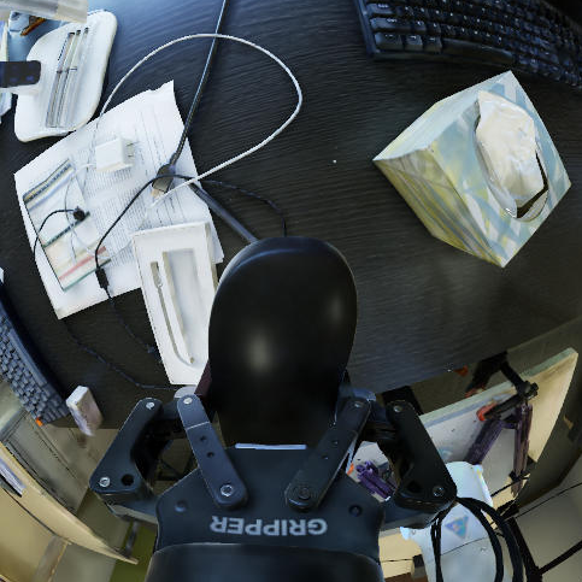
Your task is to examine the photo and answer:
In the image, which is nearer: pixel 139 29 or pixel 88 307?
pixel 139 29

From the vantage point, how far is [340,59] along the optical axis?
0.230m

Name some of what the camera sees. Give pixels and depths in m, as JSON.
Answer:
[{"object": "tissue box", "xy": [470, 193], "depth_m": 0.158}, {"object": "white charger block", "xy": [105, 157], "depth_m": 0.235}, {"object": "blue grey keyboard", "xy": [13, 360], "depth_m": 0.328}, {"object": "striped card", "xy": [52, 193], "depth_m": 0.266}, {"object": "black rounded block", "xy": [262, 382], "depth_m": 0.134}]

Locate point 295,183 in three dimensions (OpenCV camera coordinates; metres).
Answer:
(0.005, -0.111, 0.281)

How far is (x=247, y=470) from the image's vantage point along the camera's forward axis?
3.65 inches

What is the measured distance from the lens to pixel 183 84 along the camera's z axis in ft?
0.783

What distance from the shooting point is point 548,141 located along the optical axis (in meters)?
0.138

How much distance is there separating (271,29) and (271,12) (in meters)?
0.026

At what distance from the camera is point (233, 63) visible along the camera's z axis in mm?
232

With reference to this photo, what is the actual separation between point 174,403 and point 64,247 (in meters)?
0.312

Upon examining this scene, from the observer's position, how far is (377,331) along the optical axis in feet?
1.118

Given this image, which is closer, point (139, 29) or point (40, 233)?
point (139, 29)

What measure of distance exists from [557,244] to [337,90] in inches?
14.90

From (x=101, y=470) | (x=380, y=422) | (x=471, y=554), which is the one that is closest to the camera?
(x=101, y=470)

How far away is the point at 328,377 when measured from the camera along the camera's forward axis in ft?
0.451

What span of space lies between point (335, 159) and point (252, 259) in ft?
0.668

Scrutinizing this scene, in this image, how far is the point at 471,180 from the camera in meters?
0.154

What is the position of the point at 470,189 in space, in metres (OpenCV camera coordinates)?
(0.120, -0.068, 0.157)
